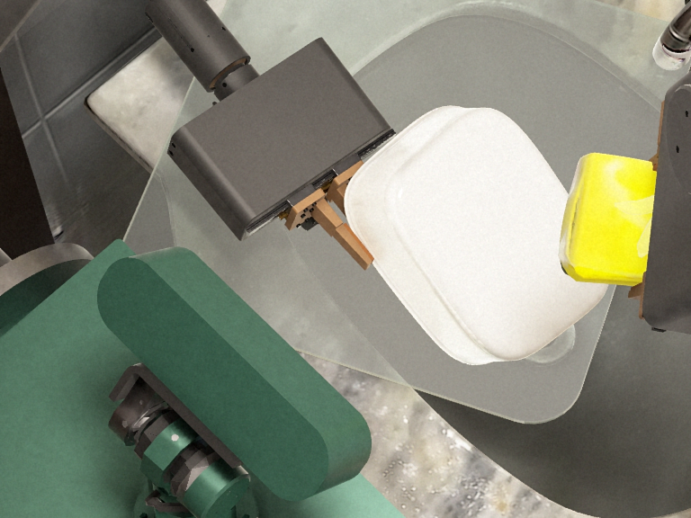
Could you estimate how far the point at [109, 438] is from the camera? Around 1.29 meters.
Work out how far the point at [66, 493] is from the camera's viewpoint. Depth: 1.28 meters.
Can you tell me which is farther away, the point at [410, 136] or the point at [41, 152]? The point at [41, 152], by depth.
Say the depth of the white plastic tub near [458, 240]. Approximately 1.64 meters.
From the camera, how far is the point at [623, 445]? 1.87 meters or so.
